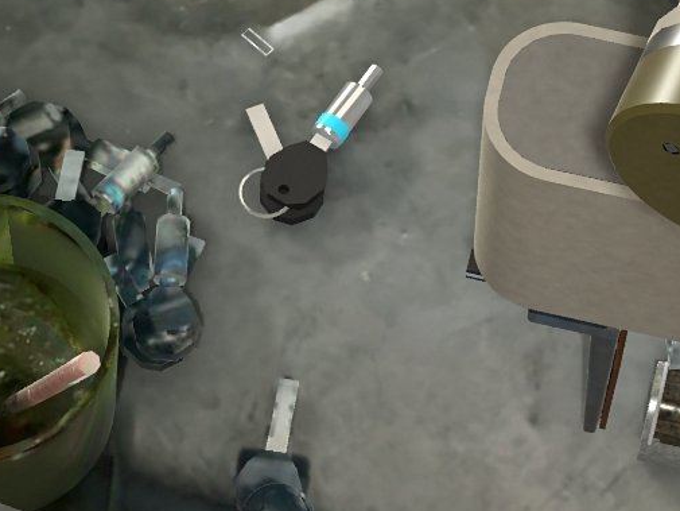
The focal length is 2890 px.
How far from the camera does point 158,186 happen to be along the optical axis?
978 millimetres

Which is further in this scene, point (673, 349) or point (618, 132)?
point (673, 349)

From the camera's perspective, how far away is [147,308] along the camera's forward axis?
94.2cm

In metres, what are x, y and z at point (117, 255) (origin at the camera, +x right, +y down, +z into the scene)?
(-0.073, 0.000, 0.959)

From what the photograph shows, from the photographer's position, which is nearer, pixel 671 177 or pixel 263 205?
pixel 671 177

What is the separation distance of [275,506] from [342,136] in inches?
5.33

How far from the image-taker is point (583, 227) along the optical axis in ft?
2.510

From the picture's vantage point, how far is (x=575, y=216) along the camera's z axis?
761 millimetres

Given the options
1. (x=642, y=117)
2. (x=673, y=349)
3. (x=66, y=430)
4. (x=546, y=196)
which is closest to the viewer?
(x=642, y=117)

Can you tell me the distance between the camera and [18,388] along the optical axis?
926mm

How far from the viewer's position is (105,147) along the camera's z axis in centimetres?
98.0

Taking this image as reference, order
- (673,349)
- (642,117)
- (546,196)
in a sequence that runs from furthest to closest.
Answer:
(673,349) > (546,196) > (642,117)

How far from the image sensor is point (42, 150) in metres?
0.980

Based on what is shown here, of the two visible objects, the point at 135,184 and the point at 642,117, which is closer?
the point at 642,117

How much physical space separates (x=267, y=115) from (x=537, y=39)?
0.243 m

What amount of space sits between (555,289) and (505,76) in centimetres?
7.3

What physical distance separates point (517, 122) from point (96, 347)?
22.7 centimetres

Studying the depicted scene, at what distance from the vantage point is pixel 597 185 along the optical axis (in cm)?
74.6

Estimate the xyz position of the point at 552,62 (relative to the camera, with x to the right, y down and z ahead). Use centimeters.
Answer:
(5.6, -5.1, 76.2)

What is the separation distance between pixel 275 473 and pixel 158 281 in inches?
2.98

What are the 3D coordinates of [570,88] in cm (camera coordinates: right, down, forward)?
(6.0, -4.4, 75.8)

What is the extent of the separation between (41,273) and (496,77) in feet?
0.775

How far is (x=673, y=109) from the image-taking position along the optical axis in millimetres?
580
